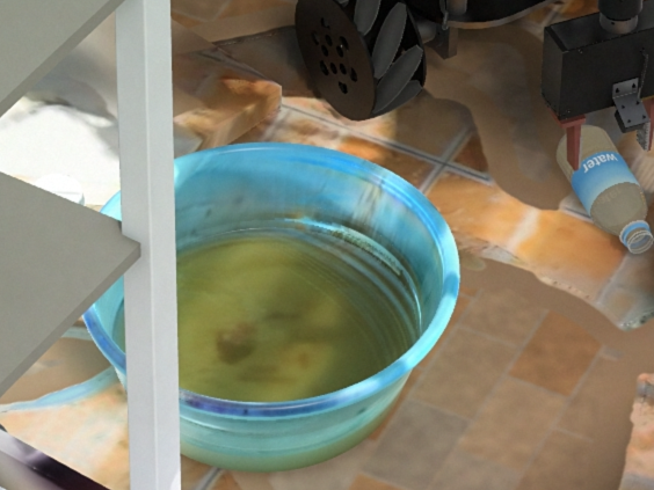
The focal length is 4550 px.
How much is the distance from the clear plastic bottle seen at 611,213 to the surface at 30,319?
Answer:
3.5 feet
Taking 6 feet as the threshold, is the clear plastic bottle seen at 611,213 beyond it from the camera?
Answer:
yes
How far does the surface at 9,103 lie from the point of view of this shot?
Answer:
11.0 feet
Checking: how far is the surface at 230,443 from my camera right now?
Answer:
14.0 feet
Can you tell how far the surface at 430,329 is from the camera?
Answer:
14.0 feet
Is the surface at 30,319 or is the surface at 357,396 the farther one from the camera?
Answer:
the surface at 357,396
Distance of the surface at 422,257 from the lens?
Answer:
14.4 feet
